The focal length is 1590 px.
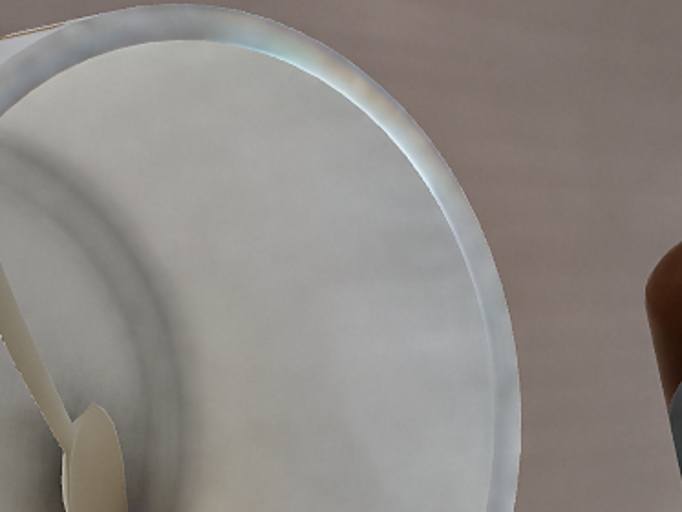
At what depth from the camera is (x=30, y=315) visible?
0.733ft

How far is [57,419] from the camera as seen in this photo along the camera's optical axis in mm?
186

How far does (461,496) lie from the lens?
0.184 meters

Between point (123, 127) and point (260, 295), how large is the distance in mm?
30

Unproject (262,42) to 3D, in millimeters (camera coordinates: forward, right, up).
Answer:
(163, -8, 22)

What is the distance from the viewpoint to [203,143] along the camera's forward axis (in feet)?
0.656

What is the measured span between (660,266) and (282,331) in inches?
5.55

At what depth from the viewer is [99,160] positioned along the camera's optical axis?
21.8 centimetres

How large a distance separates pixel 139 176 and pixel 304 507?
0.050 m

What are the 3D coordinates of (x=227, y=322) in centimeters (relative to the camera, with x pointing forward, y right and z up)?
(22.4, -1.6, -0.9)

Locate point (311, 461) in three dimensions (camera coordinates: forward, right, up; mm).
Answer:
(210, -4, -27)

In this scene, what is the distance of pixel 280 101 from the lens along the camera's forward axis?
0.180 meters

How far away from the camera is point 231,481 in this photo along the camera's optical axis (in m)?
0.224

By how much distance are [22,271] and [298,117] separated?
2.38 inches

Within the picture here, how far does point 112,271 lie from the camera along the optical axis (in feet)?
0.762

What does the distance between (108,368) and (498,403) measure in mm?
72

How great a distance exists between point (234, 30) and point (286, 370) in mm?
67

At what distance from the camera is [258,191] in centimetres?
20.3
